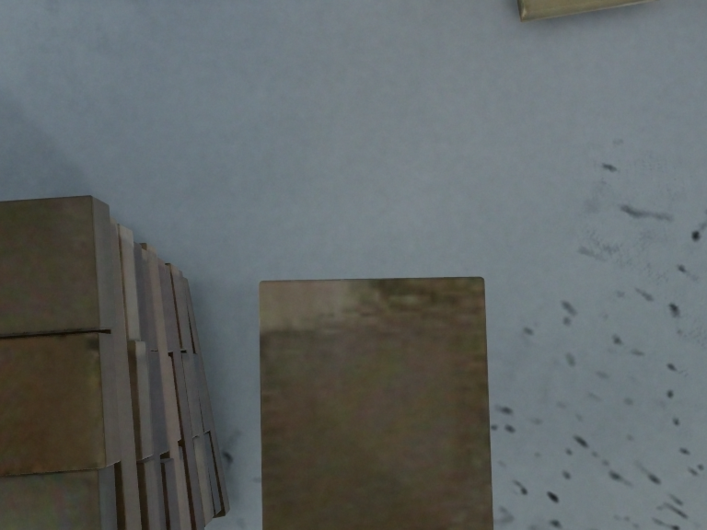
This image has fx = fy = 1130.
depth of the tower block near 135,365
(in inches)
8.4

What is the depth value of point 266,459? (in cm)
11.0

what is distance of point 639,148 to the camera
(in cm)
34.6

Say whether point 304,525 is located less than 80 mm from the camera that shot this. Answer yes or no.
No.

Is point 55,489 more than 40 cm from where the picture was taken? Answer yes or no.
No.

